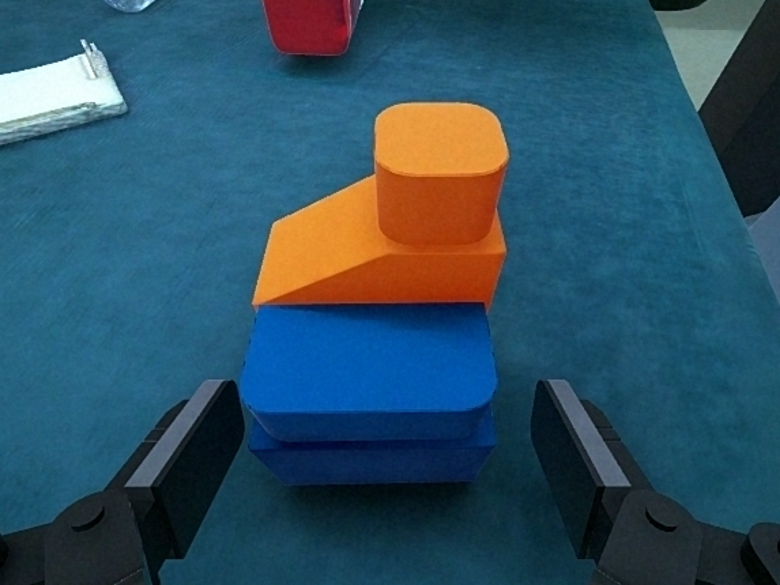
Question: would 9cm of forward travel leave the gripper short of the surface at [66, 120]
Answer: yep

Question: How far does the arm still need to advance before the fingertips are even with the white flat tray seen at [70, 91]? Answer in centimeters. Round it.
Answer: The forward offset of the white flat tray seen at [70, 91] from the gripper's fingertips along the tool axis is 21cm.

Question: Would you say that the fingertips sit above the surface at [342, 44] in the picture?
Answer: Nope.

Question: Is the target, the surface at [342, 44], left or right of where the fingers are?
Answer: Relative to the end effector, the surface at [342, 44] falls on the left.

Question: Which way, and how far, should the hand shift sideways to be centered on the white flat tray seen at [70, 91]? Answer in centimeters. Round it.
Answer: The left-right offset of the white flat tray seen at [70, 91] with respect to the end effector is 23cm left.

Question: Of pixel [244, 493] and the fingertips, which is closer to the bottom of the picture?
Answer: Pixel [244, 493] is nearer the bottom of the picture than the fingertips.

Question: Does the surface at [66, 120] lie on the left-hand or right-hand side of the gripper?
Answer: Relative to my fingers, the surface at [66, 120] is on my left.

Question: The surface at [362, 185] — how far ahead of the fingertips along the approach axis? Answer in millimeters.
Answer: For the fingertips to be even with the surface at [362, 185], the arm must advance 15mm.

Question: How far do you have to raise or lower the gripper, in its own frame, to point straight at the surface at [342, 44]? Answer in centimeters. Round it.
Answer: The up/down move of the end effector in its own frame that lines it up with the surface at [342, 44] is 13cm up.

